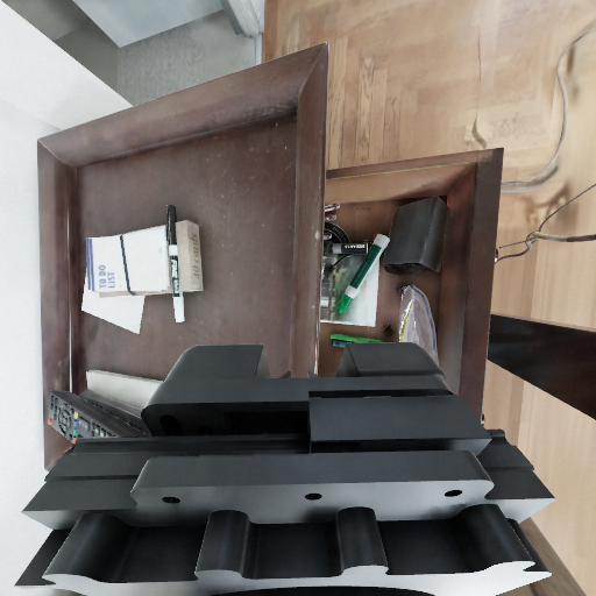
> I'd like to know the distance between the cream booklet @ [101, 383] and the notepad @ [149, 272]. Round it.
around 20 centimeters
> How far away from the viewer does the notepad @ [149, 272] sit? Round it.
around 25 centimeters
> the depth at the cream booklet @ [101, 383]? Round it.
around 30 centimeters
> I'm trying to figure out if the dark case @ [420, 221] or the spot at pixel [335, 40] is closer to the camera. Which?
the dark case @ [420, 221]
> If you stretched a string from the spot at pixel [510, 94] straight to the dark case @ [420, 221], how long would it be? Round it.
around 90 centimeters
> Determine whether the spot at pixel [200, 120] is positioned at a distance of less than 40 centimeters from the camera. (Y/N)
Y
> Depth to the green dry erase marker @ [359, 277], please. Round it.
around 28 centimeters
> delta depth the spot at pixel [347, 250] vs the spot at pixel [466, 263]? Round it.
around 9 centimeters
